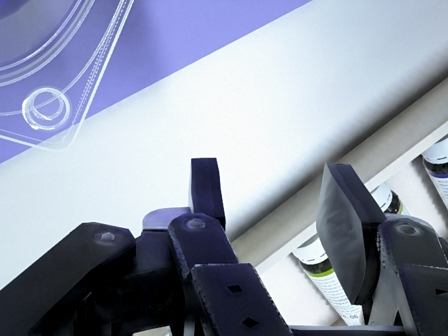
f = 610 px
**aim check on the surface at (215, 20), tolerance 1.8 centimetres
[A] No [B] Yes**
[A] No

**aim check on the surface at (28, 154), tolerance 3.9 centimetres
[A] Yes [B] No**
[B] No

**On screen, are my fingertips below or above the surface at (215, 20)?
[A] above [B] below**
[B] below

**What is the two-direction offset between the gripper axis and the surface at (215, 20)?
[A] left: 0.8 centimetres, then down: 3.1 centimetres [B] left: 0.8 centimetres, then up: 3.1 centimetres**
[B] left: 0.8 centimetres, then up: 3.1 centimetres

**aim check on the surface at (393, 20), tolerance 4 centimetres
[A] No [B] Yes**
[A] No

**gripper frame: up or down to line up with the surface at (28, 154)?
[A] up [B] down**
[B] down

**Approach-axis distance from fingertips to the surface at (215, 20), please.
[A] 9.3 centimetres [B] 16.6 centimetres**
[A] 9.3 centimetres

